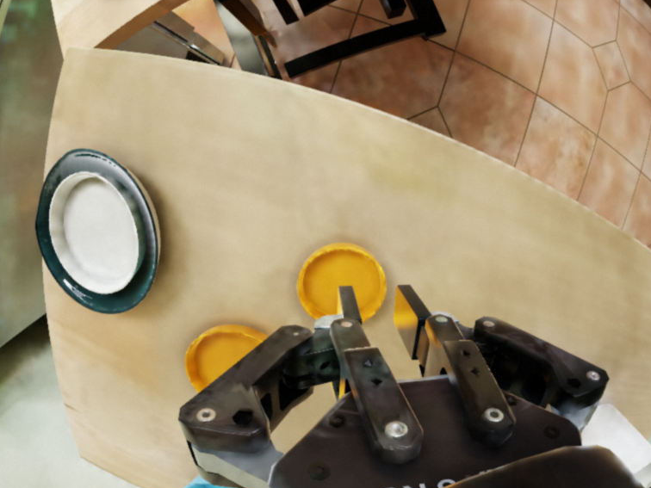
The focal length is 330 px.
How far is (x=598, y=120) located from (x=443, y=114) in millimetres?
709

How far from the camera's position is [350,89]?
99.3 cm

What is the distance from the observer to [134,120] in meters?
0.200

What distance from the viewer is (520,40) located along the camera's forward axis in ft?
2.973

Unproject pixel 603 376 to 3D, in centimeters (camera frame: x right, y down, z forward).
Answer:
(9.1, 4.3, 7.7)

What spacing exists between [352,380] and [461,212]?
0.166 metres

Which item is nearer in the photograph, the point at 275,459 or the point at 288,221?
the point at 275,459

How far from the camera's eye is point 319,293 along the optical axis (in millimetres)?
231

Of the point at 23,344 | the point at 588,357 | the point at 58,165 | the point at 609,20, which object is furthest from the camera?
the point at 609,20

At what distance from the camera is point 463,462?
6.0 cm

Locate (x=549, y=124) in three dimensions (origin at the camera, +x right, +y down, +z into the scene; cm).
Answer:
(83.0, -44.3, 99.1)

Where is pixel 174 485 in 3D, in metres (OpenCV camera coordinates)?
(-0.199, 0.320, 0.330)

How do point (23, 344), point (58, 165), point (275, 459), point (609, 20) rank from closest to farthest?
point (275, 459) < point (58, 165) < point (23, 344) < point (609, 20)

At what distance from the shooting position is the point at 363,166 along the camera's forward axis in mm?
208

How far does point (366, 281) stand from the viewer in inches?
8.97

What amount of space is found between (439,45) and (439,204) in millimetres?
1008

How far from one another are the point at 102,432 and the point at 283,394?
0.373 metres

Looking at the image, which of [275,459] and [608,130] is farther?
[608,130]

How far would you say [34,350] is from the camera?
47.2 centimetres

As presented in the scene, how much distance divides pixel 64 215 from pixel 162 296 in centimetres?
11.0

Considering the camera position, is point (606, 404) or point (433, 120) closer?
point (606, 404)

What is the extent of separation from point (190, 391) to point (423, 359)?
23.4 centimetres

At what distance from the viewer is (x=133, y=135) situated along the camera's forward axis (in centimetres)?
20.3
